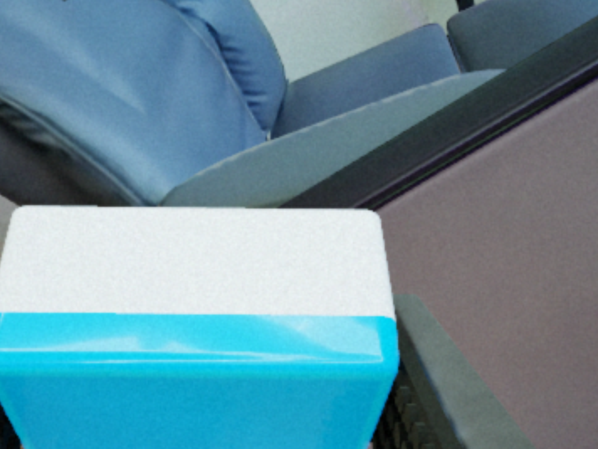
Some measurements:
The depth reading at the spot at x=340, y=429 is 10.1 cm.
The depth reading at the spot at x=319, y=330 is 9.1 cm.
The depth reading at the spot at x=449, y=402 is 8.2 cm.
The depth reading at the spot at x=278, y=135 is 105.8 cm.
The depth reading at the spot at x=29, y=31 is 69.6 cm.
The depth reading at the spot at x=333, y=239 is 10.0 cm.
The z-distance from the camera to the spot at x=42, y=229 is 9.7 cm.
